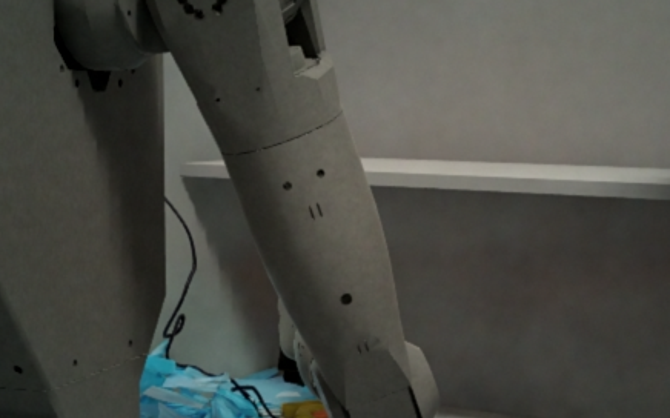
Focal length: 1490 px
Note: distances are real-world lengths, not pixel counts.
The Euclidean distance from point (62, 297) to point (394, 404) measures 1.0 feet.
Point (315, 414) has a depth from the camera of 6.6 feet.
Point (62, 297) sits 4.1 feet from the camera.
Measured from the camera, point (285, 195) is 4.1 feet away.
From where the picture was taken, point (394, 404) is about 4.4 feet away.
Point (66, 180) appears at a camera distance of 4.2 feet.
Point (29, 326) sits 4.0 feet from the camera.
In this image, the depth of point (112, 255) is roughly 4.4 feet.
